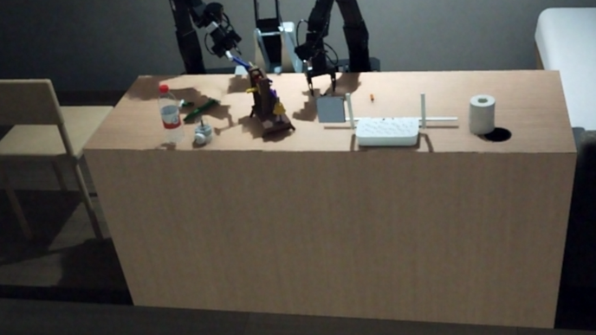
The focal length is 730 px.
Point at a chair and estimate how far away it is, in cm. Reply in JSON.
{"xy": [22, 99], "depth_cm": 291.4}
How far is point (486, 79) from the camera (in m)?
2.632
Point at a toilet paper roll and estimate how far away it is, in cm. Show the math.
Position in the image: (479, 114)
Endpoints: (480, 134), (482, 95)
Apparent size = sqrt((482 - 480)^2 + (134 - 95)^2) = 39 px
Physical size ≈ 12.4 cm
Depth = focal length * physical size / apparent size = 730 * 12.4 / 39 = 232.1 cm
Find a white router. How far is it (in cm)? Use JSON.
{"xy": [399, 132], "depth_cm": 232.8}
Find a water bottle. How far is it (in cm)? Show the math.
Position in the image: (167, 111)
Endpoints: (170, 92), (176, 144)
Apparent size = sqrt((176 - 170)^2 + (144 - 92)^2) = 52 px
Physical size ≈ 18.1 cm
Depth = focal length * physical size / apparent size = 730 * 18.1 / 52 = 254.1 cm
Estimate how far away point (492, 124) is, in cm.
232.9
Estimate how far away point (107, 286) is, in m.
3.084
